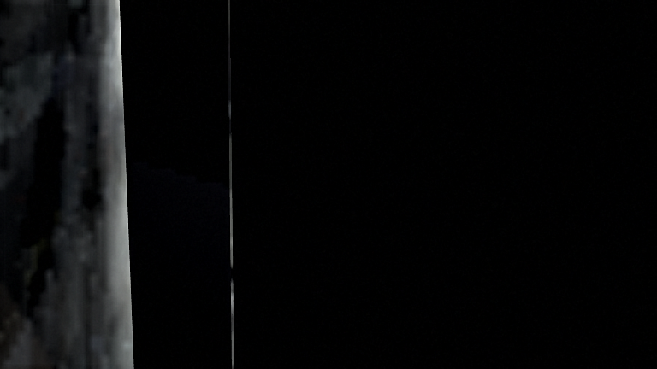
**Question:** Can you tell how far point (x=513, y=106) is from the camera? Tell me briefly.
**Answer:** 3.84 meters or so.

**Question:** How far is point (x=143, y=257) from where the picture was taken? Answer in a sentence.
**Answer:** The depth is 4.12 meters.

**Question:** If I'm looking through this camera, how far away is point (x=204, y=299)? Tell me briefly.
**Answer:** 4.14 meters.

